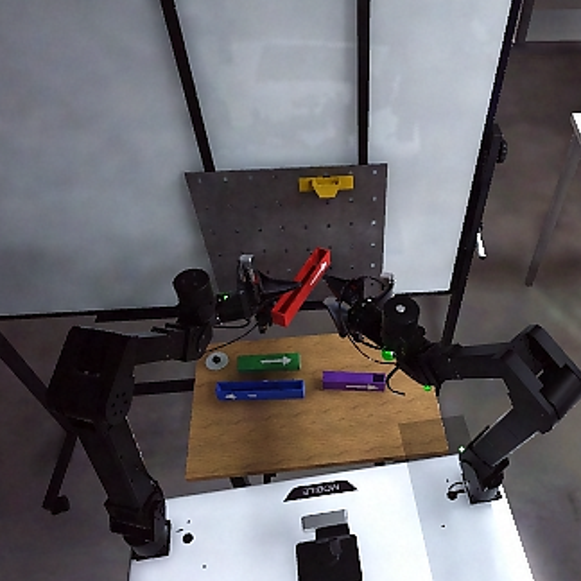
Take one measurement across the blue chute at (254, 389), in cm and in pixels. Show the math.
True size: about 20.1 cm
Endpoints: (215, 389), (304, 389)
Size in pixels = 304 - 215 = 89 px
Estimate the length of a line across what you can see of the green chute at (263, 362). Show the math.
True size: about 14.0 cm
Endpoints: (236, 364), (299, 361)
Size in pixels = sqrt((299 - 236)^2 + (364 - 361)^2) = 63 px
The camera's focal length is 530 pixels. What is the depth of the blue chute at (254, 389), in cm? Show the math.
Depth = focal length * true size / size in pixels = 530 * 20.1 / 89 = 119.7 cm
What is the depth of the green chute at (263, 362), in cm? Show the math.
Depth = focal length * true size / size in pixels = 530 * 14.0 / 63 = 117.8 cm
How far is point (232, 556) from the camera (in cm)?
94.4
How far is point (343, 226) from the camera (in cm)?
118.3
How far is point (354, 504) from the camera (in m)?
1.00
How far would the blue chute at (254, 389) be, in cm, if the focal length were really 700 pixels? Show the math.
Depth = focal length * true size / size in pixels = 700 * 20.1 / 89 = 158.1 cm
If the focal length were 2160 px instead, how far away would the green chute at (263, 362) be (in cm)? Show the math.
Depth = focal length * true size / size in pixels = 2160 * 14.0 / 63 = 480.0 cm
